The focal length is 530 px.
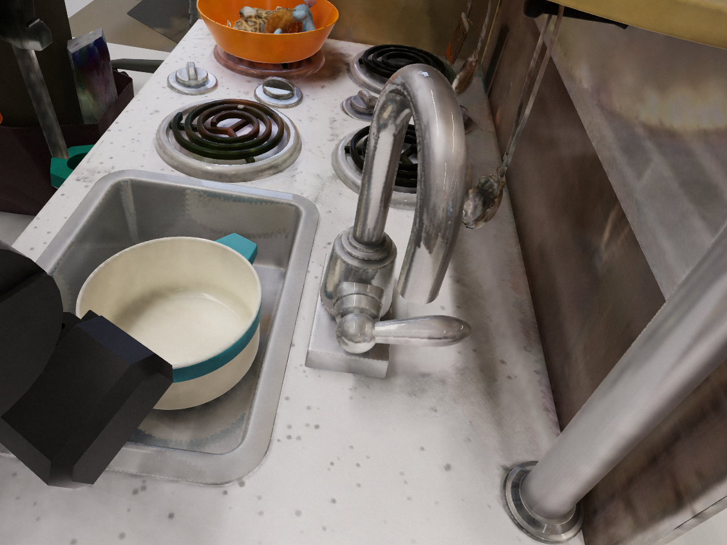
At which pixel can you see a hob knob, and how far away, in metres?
[288,89], 0.563 metres

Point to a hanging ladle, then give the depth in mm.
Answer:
(489, 205), 352 mm

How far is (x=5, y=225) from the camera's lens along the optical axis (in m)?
1.16

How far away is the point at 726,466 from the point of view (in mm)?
195

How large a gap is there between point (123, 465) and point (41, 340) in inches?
6.11

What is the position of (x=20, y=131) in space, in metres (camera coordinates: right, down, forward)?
(-0.654, -0.269, 0.985)

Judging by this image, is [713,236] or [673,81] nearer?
[713,236]

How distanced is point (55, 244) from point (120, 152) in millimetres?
127

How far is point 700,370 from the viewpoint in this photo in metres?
0.18

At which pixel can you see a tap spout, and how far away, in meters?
(403, 94), 0.213 meters

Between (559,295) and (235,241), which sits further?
(235,241)

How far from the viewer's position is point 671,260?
20.1cm

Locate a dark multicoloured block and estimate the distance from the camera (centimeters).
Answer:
(87, 46), 101.8 centimeters

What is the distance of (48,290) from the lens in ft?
0.46

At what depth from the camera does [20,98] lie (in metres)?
0.96

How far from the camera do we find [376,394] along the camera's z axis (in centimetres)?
32.6

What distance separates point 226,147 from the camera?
0.46m

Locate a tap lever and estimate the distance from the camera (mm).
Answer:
(442, 329), 294 mm

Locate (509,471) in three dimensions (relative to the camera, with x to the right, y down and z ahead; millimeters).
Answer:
(82, 112, 301)

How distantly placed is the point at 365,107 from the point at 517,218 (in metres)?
0.21

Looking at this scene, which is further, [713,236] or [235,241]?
[235,241]

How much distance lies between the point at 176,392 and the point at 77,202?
18.3cm
